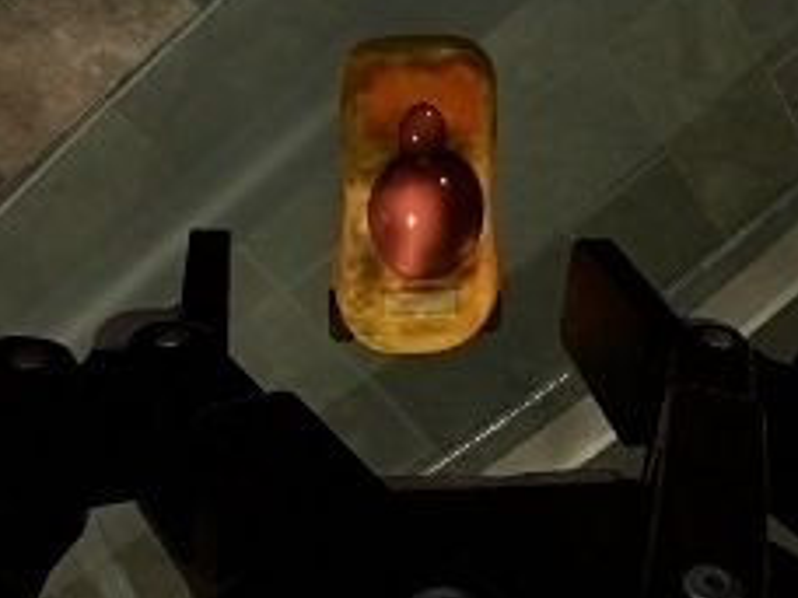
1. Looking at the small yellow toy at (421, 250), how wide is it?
Around 3.4 centimeters, I'd say.
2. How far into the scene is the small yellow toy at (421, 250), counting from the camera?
19.5 centimeters from the camera.
